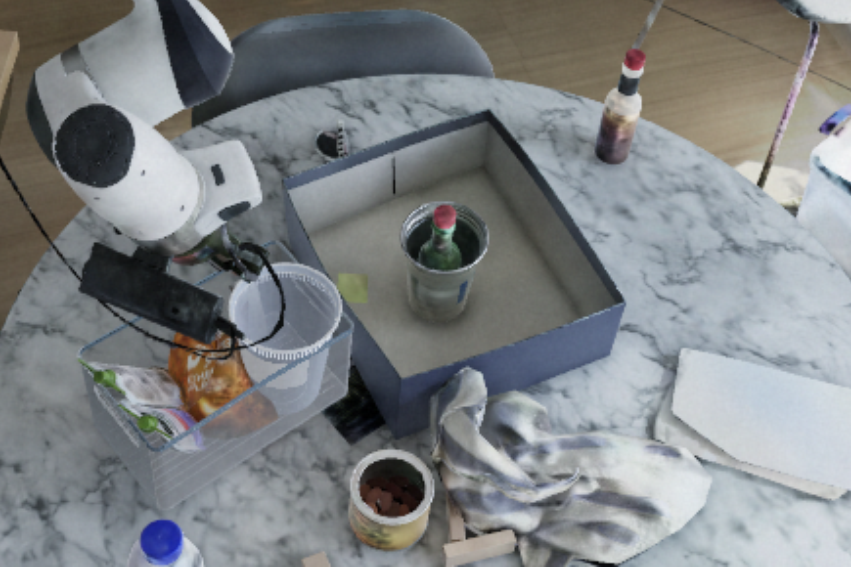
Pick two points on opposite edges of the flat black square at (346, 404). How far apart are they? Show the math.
Physical size ~ 5.6 cm
Opposite edges: (327, 418), (368, 391)
Apparent size = sqrt((368 - 327)**2 + (418 - 391)**2) = 49 px
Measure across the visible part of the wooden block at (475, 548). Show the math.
Physical size ~ 7.9 cm
Opposite edges: (442, 557), (516, 538)
Apparent size = sqrt((516 - 442)**2 + (557 - 538)**2) = 76 px
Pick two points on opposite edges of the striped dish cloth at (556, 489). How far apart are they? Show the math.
Physical size ~ 27.0 cm
Opposite edges: (430, 442), (674, 533)
Apparent size = sqrt((674 - 430)**2 + (533 - 442)**2) = 260 px
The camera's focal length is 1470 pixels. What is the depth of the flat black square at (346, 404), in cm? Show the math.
Depth = focal length * physical size / apparent size = 1470 * 5.6 / 49 = 168.0 cm
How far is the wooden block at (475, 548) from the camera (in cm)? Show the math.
Depth = focal length * physical size / apparent size = 1470 * 7.9 / 76 = 152.8 cm
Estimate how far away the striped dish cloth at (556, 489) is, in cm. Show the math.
Depth = focal length * physical size / apparent size = 1470 * 27.0 / 260 = 152.7 cm
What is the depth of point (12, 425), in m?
1.581
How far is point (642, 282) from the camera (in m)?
1.775
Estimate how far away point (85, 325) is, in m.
1.673
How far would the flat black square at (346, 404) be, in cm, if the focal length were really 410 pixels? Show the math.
Depth = focal length * physical size / apparent size = 410 * 5.6 / 49 = 46.9 cm
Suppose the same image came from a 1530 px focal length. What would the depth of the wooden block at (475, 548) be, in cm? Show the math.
Depth = focal length * physical size / apparent size = 1530 * 7.9 / 76 = 159.0 cm
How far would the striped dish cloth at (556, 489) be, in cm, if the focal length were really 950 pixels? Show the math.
Depth = focal length * physical size / apparent size = 950 * 27.0 / 260 = 98.7 cm
